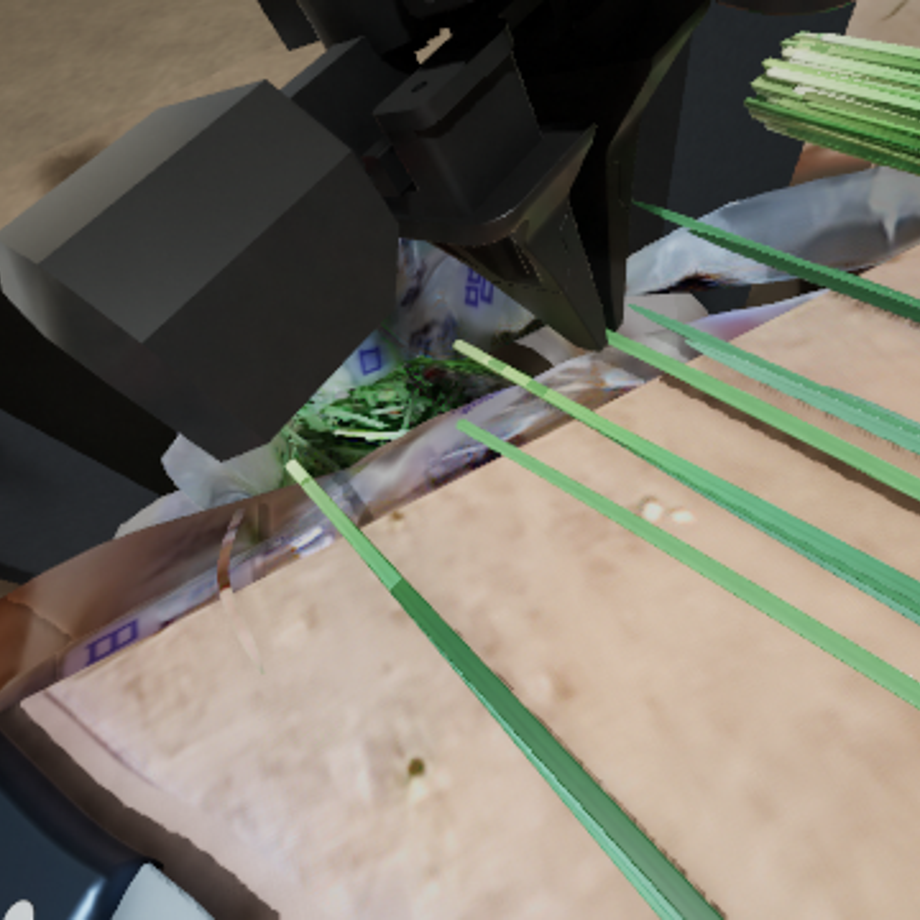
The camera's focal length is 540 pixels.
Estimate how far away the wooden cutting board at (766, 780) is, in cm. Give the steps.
True size ≈ 6.0 cm
Edge pixels: (697, 891), (841, 661)
Size in the image = √((841 − 697)² + (891 − 661)²) = 271 px
Distance from the camera = focal length × true size / size in the image = 540 × 6.0 / 271 = 12.0 cm
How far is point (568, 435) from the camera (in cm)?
16.5
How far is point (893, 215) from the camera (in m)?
0.26
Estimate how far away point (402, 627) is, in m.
0.14
